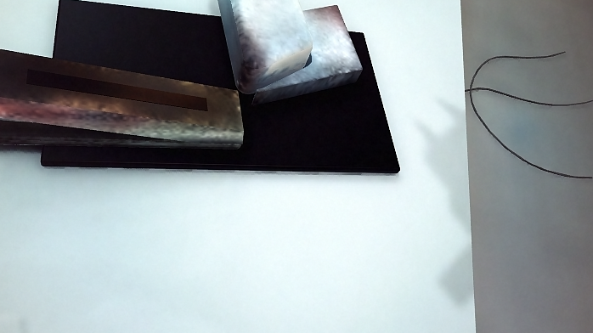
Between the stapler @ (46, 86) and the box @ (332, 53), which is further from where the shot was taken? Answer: box
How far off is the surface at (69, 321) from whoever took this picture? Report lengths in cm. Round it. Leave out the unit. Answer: 23
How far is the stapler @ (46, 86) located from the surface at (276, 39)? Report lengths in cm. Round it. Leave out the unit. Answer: 12
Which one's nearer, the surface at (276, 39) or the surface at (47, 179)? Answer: surface at (47, 179)
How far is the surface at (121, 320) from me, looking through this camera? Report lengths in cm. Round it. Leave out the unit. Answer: 24
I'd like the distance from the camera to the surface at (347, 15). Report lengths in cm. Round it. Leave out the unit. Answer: 39
